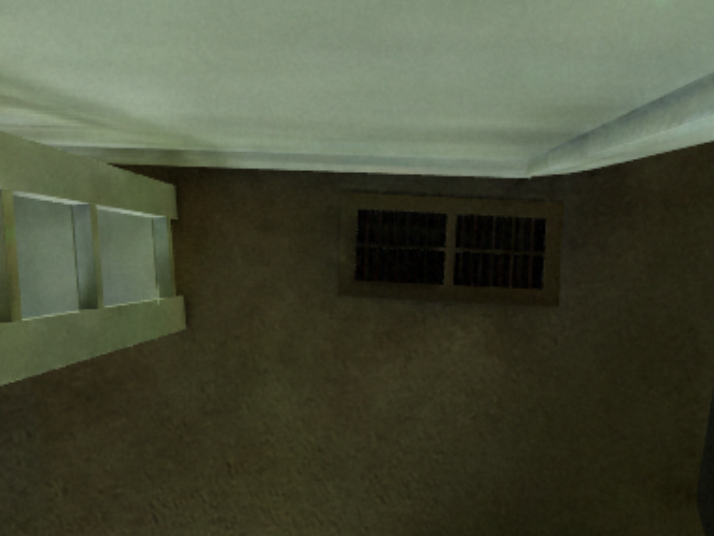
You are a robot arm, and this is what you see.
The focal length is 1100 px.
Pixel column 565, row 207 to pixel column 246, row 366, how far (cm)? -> The distance is about 45.7 centimetres.
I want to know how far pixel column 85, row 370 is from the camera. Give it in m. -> Maybe 1.436 metres.
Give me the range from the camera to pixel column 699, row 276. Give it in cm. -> About 139.0 centimetres from the camera.
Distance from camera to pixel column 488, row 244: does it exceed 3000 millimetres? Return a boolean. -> False
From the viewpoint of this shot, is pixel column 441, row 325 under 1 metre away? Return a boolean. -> False
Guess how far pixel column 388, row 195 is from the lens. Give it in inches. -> Depth: 55.3 inches.
